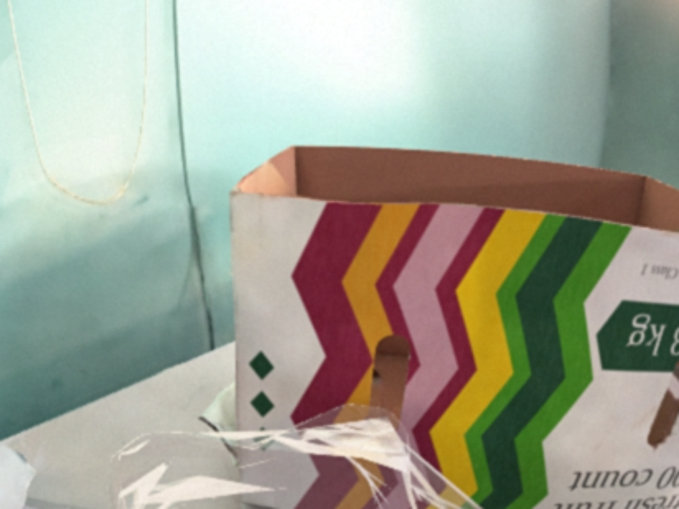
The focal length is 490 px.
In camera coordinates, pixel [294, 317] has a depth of 0.340 metres.
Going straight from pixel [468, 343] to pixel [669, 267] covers 0.162 metres.
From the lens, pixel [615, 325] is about 0.316 metres away.
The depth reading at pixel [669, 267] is 0.300 metres.
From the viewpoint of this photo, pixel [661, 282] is 0.304 metres away.
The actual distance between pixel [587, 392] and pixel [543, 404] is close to 0.037 metres.
